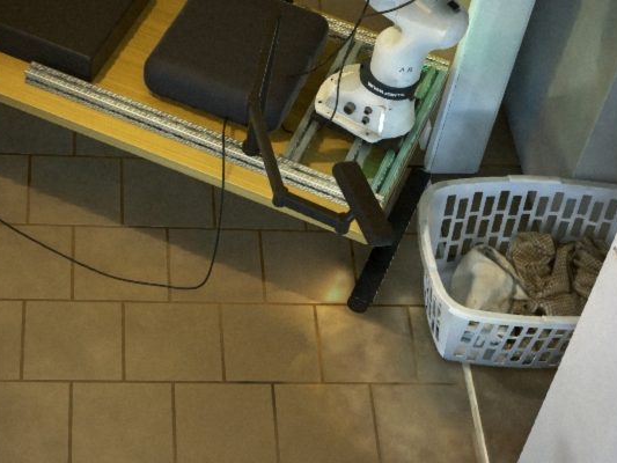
Q: The white laundry basket near (428,210): less than 2 m from camera? Write 1 for yes and 0 for no.
A: 0
Q: How far is the point at (287,10) from where the picture was taken in meters?
A: 3.43 m
Q: 8 m: is the point at (125,52) farther than that from the camera? Write 1 for yes and 0 for no.
A: 0
Q: Please report the distance between the lens and the point at (498,427). I need it in meters.
A: 3.37 m
Q: Say the depth of the point at (19,251). I need it in meters.
A: 3.50 m
Q: Distance from the point at (323,413) to the white laundry basket near (428,210) in meters?
A: 0.53 m
Q: Find the depth of the point at (479,88). I need it in meters.
A: 3.63 m
Q: For the log: distance between the point at (479,88) and the point at (498,427) in meters?
A: 0.82 m
